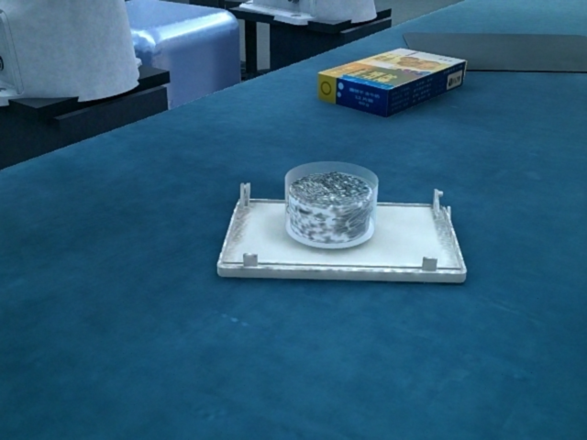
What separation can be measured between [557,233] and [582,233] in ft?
0.055

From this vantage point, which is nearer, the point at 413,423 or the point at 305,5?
the point at 413,423

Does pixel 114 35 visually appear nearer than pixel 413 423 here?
No

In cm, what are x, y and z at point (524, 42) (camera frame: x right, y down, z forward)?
(31.4, -24.2, 94.5)

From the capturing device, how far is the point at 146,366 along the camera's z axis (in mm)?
328

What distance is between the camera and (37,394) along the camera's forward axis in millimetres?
310

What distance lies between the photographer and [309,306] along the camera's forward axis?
1.226 feet

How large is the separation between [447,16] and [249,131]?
2.085 ft

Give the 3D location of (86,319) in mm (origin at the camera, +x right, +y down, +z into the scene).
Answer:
(-108, 52, 361)

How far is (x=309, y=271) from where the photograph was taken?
1.294 feet

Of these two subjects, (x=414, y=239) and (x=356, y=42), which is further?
(x=356, y=42)

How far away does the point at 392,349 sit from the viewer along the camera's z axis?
0.340 metres

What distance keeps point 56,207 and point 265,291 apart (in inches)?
7.17

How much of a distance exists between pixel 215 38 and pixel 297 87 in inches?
10.72

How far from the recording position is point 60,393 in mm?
310

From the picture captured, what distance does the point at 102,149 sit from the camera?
1.903ft

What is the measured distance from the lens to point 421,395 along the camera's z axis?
0.311 m
